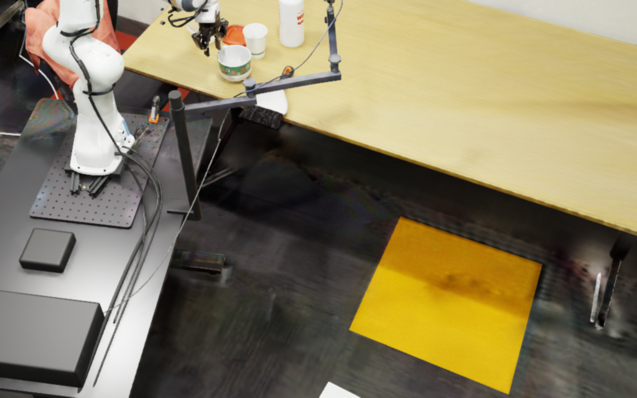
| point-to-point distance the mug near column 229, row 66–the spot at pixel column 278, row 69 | 0.2 m |
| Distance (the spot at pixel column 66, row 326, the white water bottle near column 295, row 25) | 1.4 m |
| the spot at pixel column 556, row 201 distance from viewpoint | 2.3 m |
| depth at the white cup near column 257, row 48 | 2.7 m |
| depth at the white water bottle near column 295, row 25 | 2.7 m |
